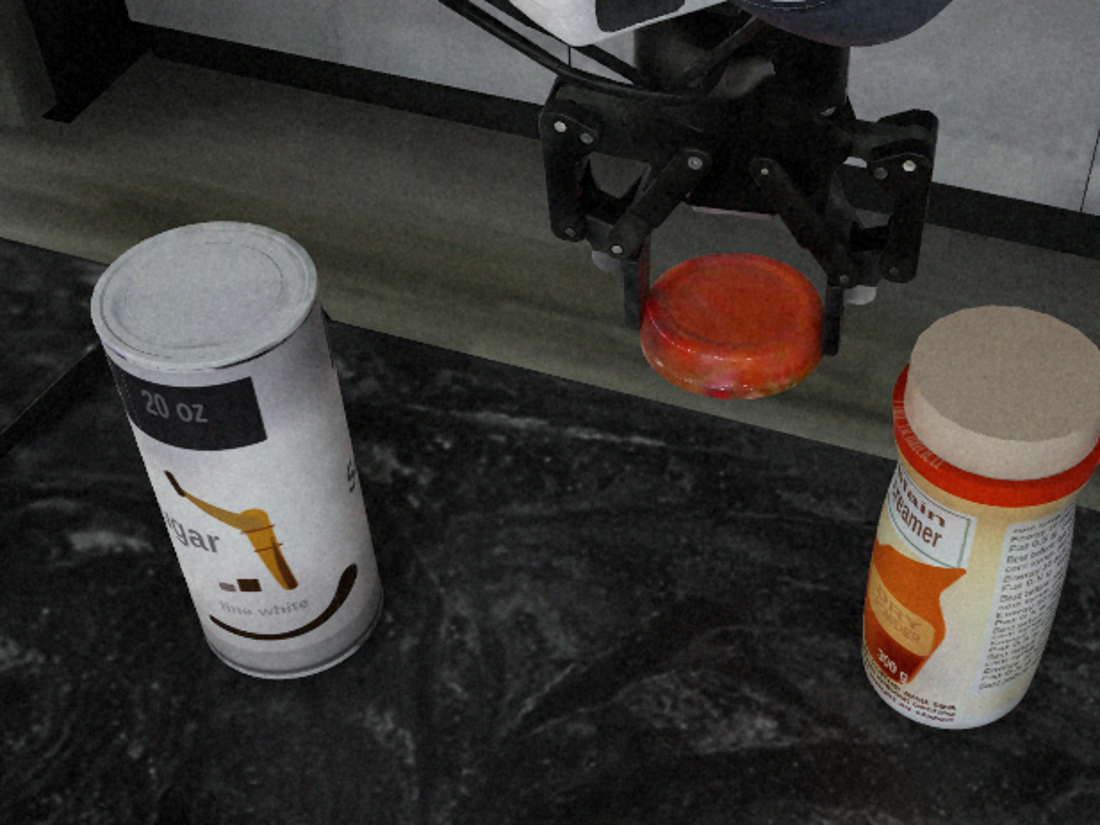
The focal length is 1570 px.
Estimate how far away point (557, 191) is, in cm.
58.4
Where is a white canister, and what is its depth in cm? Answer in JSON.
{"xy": [282, 563], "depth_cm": 60.3}
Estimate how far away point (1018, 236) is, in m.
2.402
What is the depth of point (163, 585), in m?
0.689
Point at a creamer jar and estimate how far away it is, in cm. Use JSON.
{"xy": [945, 628], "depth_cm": 58.7}
